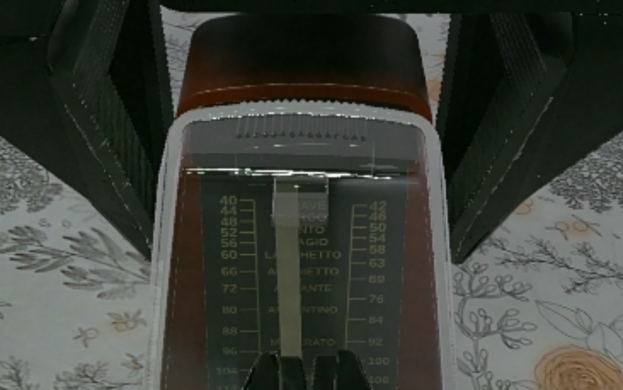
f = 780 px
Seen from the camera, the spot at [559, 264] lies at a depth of 14.2 inches.
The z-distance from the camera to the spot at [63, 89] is 4.1 inches.
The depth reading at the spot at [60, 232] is 14.6 inches.
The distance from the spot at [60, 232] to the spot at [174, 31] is 7.4 inches.
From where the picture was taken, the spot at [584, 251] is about 14.4 inches away.
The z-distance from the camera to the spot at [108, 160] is 4.8 inches.
